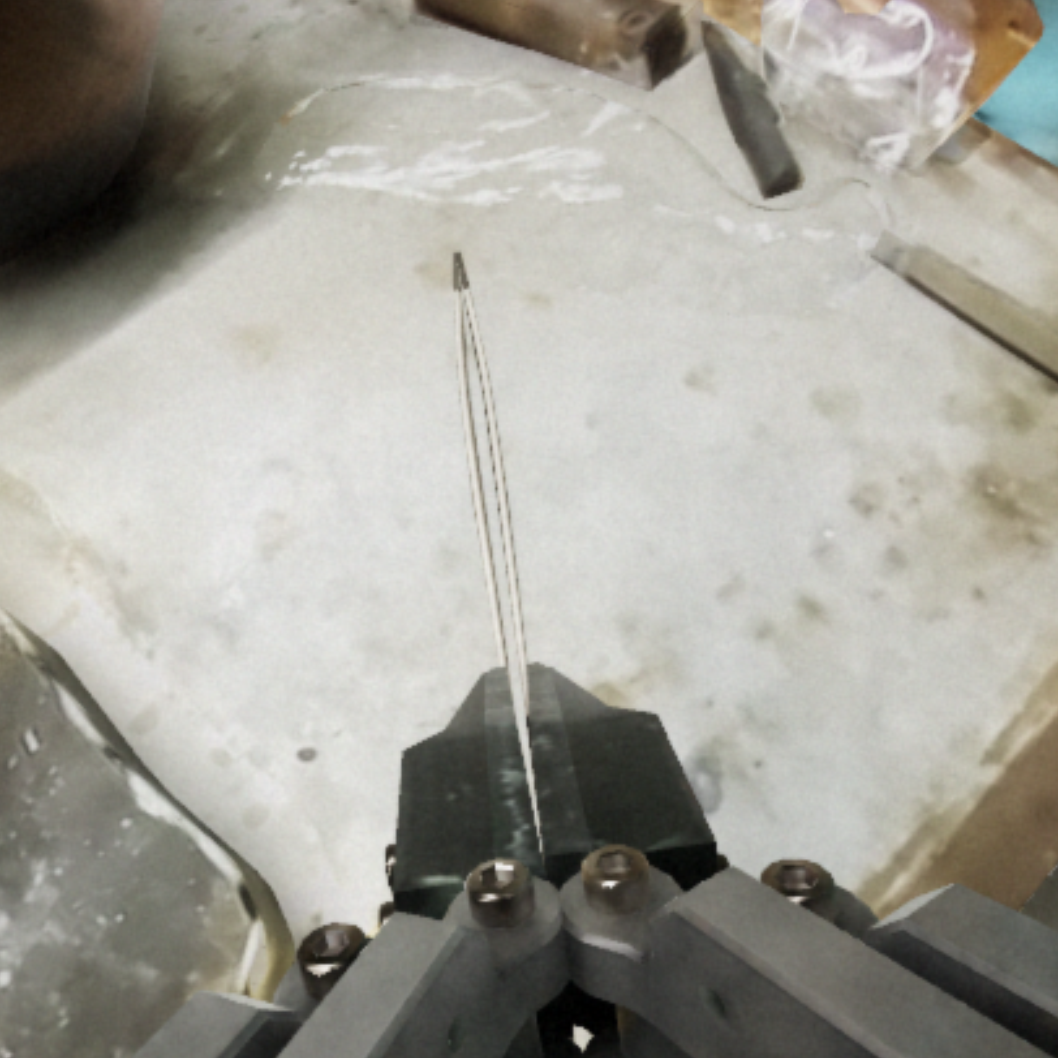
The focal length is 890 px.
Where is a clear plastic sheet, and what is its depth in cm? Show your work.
Position in the image: (678, 238)
Edges: (289, 107), (877, 270)
Apparent span = sqrt((877 - 289)^2 + (270 - 107)^2) = 610 px
Actual span: about 19.3 cm
Depth = focal length * actual span / apparent span = 890 * 19.3 / 610 = 28.2 cm
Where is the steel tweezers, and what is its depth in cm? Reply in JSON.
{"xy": [514, 579], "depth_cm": 14.2}
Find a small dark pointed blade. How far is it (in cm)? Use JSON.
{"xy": [728, 71], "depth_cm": 28.7}
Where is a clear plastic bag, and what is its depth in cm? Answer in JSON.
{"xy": [853, 61], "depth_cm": 26.1}
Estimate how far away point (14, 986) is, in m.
0.158
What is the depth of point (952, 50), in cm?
25.3
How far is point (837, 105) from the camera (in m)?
0.269
